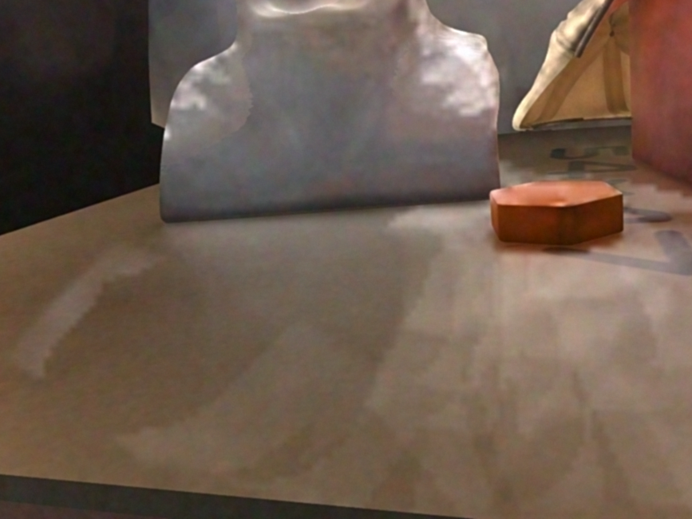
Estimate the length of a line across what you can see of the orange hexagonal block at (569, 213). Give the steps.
Real size ≈ 5.0 cm
Opposite edges: (490, 213), (623, 213)
Size in pixels = 623 - 490 = 133 px
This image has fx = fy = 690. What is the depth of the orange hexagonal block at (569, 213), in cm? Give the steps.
Depth = focal length * real size / size in pixels = 690 * 5.0 / 133 = 25.9 cm
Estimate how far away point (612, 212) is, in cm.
25.8
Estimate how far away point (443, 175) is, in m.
0.343
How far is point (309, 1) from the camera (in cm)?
30.2
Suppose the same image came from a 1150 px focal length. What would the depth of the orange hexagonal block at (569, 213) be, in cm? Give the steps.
Depth = focal length * real size / size in pixels = 1150 * 5.0 / 133 = 43.2 cm
